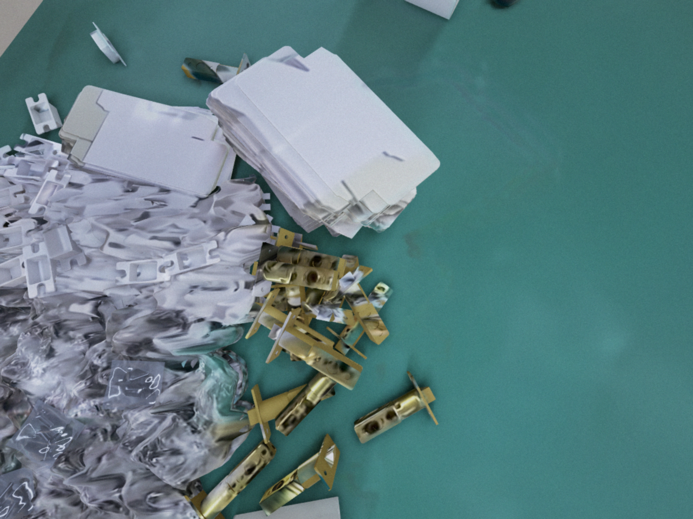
Give an estimate of the distance between the brass door latch @ x=350, y=373 and the clear bag @ x=211, y=379. 14.5 cm
The clear bag @ x=211, y=379: more than 40 cm from the lens or not? no
Which is farther from the spot the photo was taken from, the brass door latch @ x=350, y=373 or point x=105, y=326? point x=105, y=326
Would you say point x=295, y=248 lies more than 70 cm from where the camera is? no
Give the depth of point x=191, y=282 relative to the camera. 30.3 cm
Say the depth of point x=222, y=454. 28.1 cm
How far is point x=222, y=454 away from point x=305, y=282? 19.6 cm
